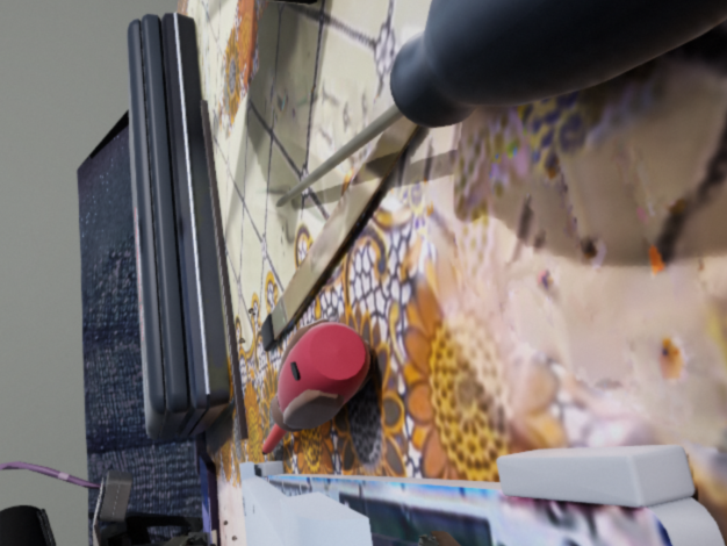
Compared with the long flat strip seen at [328, 234], is the long dark strip seen at [208, 131] farther from the camera? Return a boolean. Answer: True
Where along the depth axis is the closed black laptop seen at [155, 237], counting from the camera (meters)? Answer: Around 0.537 meters
Let me know the depth of the red screwdriver seen at [347, 363]. Answer in meters. Answer: Around 0.194 meters
Of the two, point [511, 372] and point [347, 521], which is closest to the camera? Answer: Point [347, 521]
